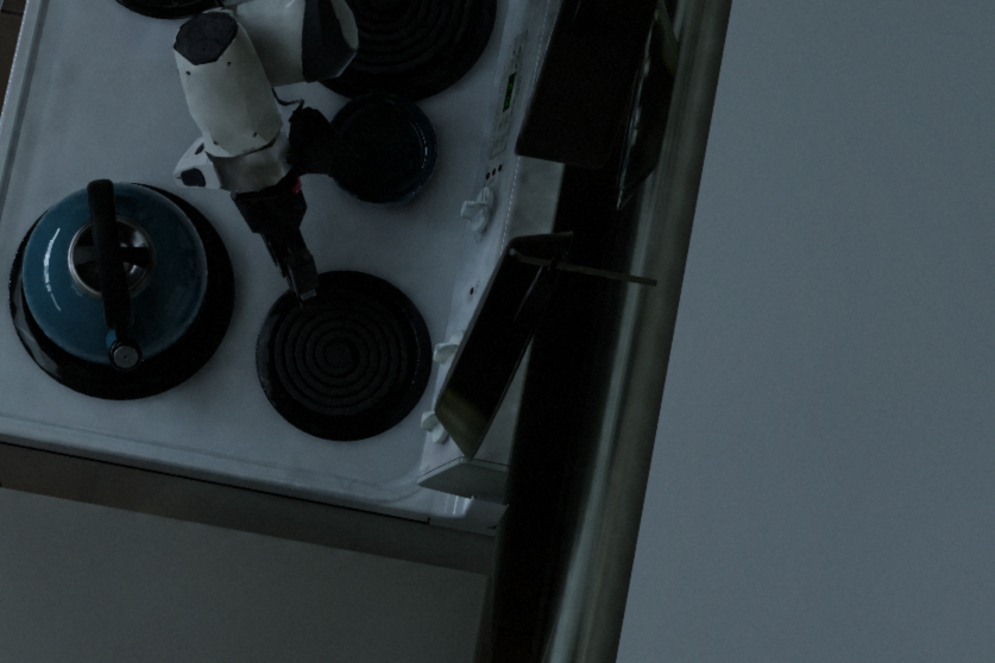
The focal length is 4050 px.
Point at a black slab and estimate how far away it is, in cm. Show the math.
Pixel: (495, 311)
Opposite edges: (452, 439), (543, 234)
Size in pixels = sqrt((543 - 452)^2 + (439 - 234)^2) = 224 px
Physical size ≈ 20.0 cm
Depth = focal length * physical size / size in pixels = 4050 * 20.0 / 224 = 361.6 cm
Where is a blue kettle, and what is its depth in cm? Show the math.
Pixel: (124, 329)
Opposite edges: (50, 208), (180, 338)
Size in pixels = sqrt((180 - 50)^2 + (338 - 208)^2) = 184 px
Physical size ≈ 19.8 cm
Depth = focal length * physical size / size in pixels = 4050 * 19.8 / 184 = 435.8 cm
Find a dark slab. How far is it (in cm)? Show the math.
Pixel: (613, 49)
Opposite edges: (539, 63), (629, 91)
Size in pixels = sqrt((629 - 539)^2 + (91 - 63)^2) = 94 px
Physical size ≈ 8.4 cm
Depth = focal length * physical size / size in pixels = 4050 * 8.4 / 94 = 361.9 cm
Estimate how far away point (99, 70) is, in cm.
450.3
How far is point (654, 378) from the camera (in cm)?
302.1
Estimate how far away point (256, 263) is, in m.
4.455
